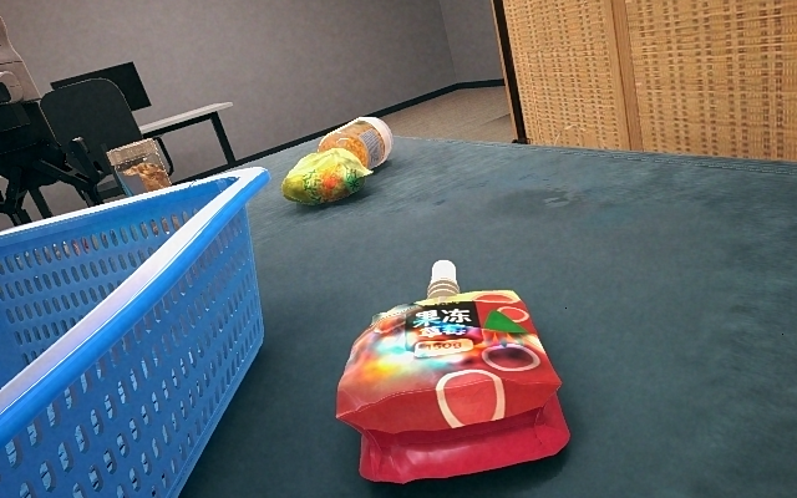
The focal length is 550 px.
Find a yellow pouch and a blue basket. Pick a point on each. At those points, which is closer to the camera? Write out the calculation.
Yellow pouch: at (308, 184), depth ~ 61.1 cm
Blue basket: at (216, 239), depth ~ 28.0 cm
Compare the depths: 28.0 < 61.1
Closer: blue basket
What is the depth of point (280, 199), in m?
0.72
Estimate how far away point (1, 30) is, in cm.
65.8
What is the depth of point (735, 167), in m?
0.42
